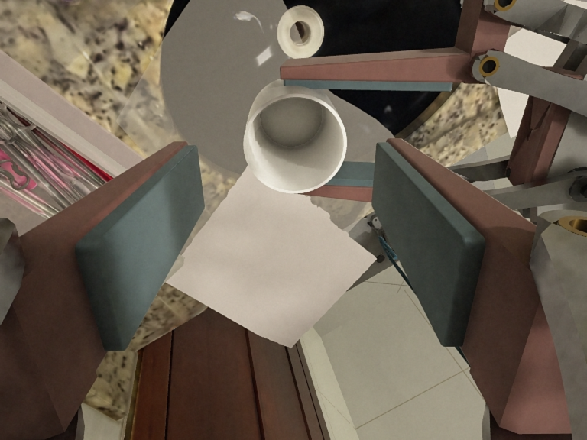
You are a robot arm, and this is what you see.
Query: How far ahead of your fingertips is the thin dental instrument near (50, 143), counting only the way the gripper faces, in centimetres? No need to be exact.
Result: 22 centimetres
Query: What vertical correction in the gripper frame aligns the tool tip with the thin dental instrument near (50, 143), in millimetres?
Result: 42 millimetres down
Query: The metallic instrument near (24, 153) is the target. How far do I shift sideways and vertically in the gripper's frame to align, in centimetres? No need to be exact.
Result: 23 centimetres left; 5 centimetres down
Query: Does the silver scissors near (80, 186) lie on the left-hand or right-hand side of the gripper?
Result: left
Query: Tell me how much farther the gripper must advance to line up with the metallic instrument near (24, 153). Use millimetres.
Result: 214 millimetres
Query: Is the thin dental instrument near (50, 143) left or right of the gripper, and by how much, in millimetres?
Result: 214 millimetres left
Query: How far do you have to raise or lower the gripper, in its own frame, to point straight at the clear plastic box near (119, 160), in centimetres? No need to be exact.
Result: 5 centimetres down
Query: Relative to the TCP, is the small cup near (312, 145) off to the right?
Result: yes
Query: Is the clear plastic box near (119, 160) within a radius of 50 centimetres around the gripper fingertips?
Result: yes
